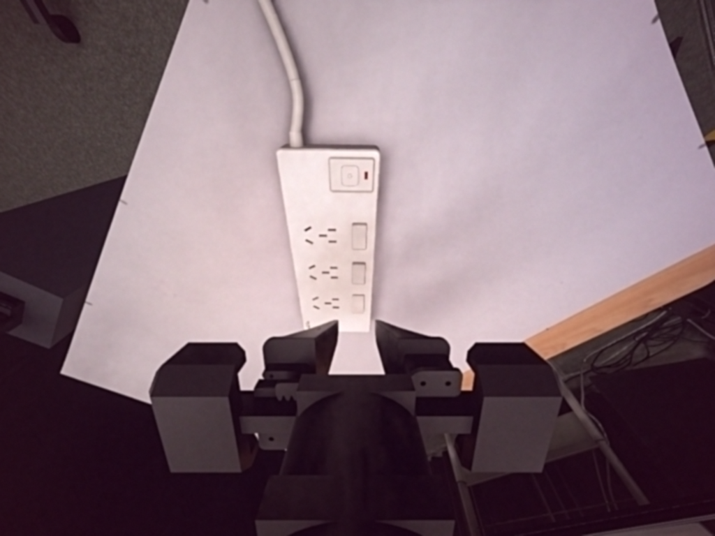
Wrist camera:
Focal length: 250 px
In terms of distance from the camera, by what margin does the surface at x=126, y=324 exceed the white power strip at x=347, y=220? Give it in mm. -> Approximately 120 mm.
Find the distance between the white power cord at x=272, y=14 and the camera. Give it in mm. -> Approximately 168 mm.
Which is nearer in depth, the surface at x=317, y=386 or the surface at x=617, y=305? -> The surface at x=317, y=386.
